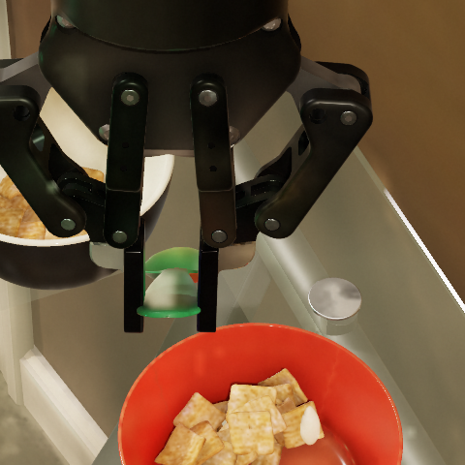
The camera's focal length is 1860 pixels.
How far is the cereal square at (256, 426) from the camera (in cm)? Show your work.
Physical size ~ 3.0 cm
Opposite edges: (256, 385), (256, 453)
Apparent size = 453 - 385 = 68 px
Distance from the camera = focal length * physical size / apparent size = 1860 * 3.0 / 68 = 82.1 cm
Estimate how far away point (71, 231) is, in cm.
63.2
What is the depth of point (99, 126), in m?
0.613
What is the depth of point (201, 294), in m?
0.649
